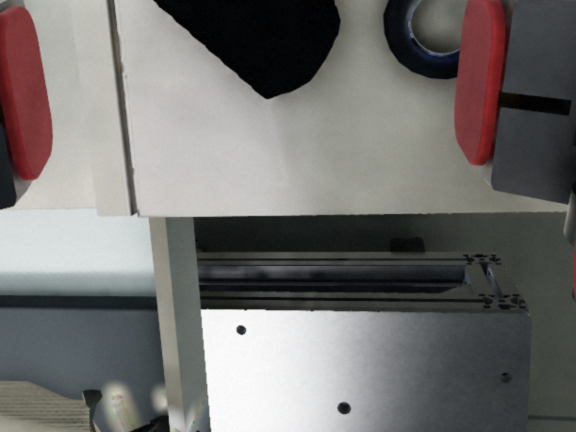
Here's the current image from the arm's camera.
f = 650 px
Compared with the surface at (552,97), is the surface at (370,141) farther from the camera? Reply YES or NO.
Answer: YES
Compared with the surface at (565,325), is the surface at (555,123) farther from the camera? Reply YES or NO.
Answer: NO
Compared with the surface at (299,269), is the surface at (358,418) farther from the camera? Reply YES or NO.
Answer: NO
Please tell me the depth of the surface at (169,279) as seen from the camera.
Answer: 36.4 cm
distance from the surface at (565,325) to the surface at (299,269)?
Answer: 48.7 cm
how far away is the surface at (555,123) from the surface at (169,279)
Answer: 27.3 cm
